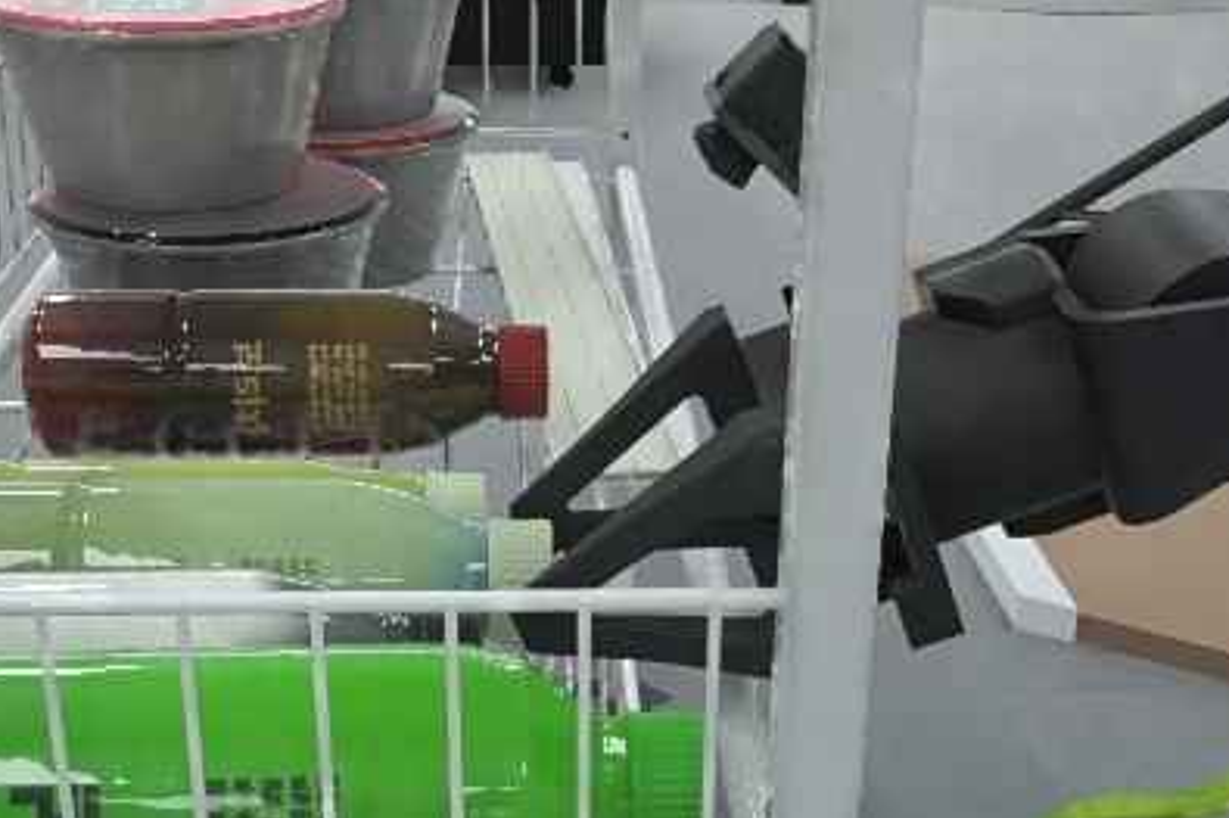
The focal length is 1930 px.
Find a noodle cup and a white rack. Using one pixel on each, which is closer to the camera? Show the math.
Noodle cup: at (116, 97), depth: about 62.0 cm
White rack: at (857, 32), depth: about 29.1 cm
Comparison: 29.1 < 62.0
Answer: white rack
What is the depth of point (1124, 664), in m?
1.315
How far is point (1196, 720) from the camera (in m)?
1.250
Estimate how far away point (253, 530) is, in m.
0.470
